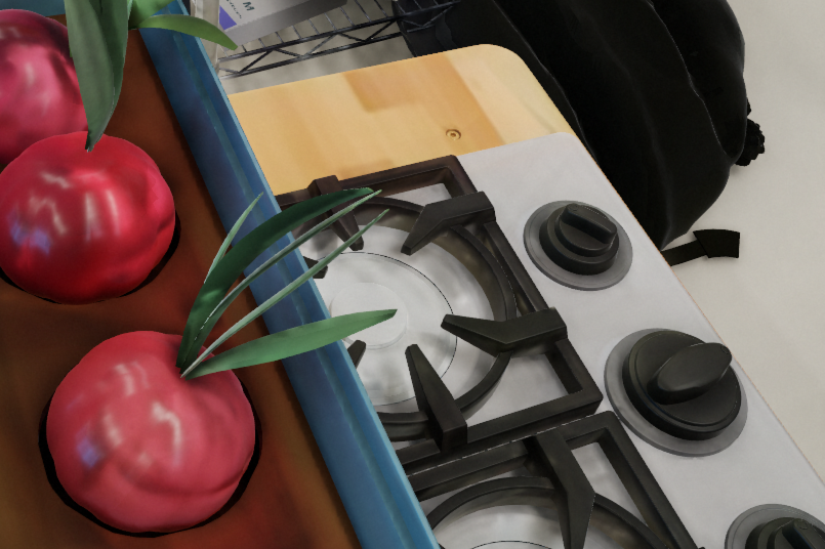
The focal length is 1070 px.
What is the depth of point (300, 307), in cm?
26.8
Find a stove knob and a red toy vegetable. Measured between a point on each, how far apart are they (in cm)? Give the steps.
Stove knob: at (578, 244), depth ≈ 46.3 cm
Red toy vegetable: at (95, 205), depth ≈ 26.9 cm
Offset across the image ≈ 17.1 cm
Depth offset = 46.3 - 26.9 = 19.4 cm
Straight-line distance = sqrt(offset across the image^2 + depth offset^2) = sqrt(17.1^2 + 19.4^2) = 25.9 cm
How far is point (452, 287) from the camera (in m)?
0.463
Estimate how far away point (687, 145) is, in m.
1.196
